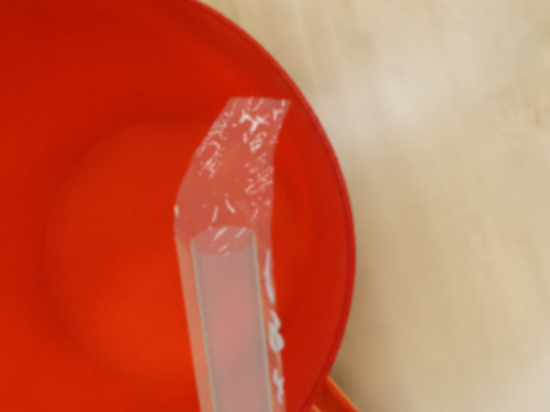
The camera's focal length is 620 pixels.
**The spot at pixel (341,78) farther than the long clear plastic strip at (225,236) by?**
Roughly 12.1 cm.

**Please report the distance between the lens and the spot at pixel (359,399).**
Roughly 22.5 cm.

**depth check: the spot at pixel (439,371) vs the spot at pixel (284,122), which is farther**
The spot at pixel (439,371).

**Tell me how far into the scene the spot at pixel (318,70) sits, measured from the camera.**
Roughly 23.4 cm.

**The spot at pixel (535,348) is how far from the camera?**
Roughly 21.6 cm.

